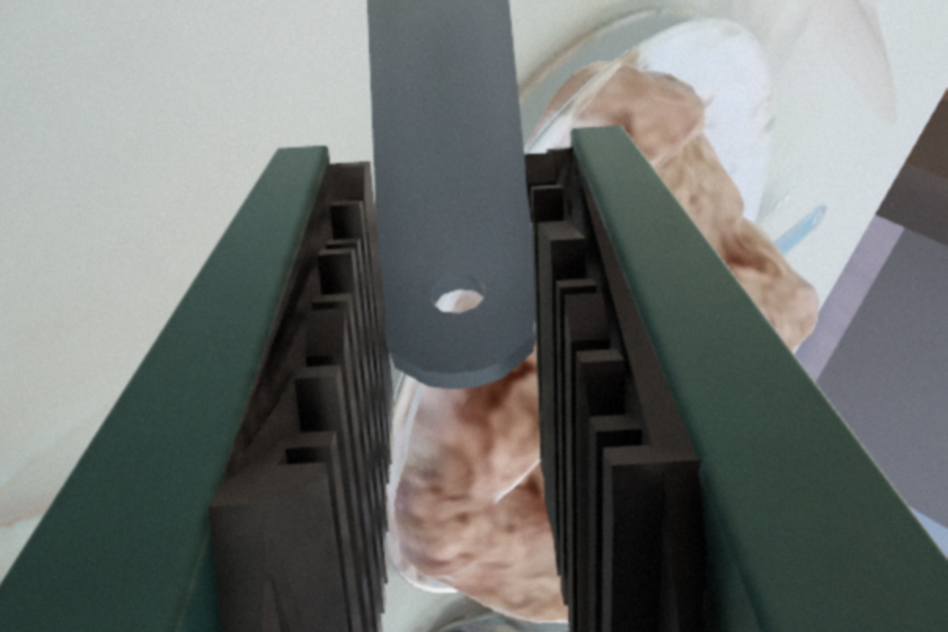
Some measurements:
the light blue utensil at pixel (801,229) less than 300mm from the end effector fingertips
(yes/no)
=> No
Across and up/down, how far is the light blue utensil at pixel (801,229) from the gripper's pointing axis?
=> Right by 172mm, down by 154mm
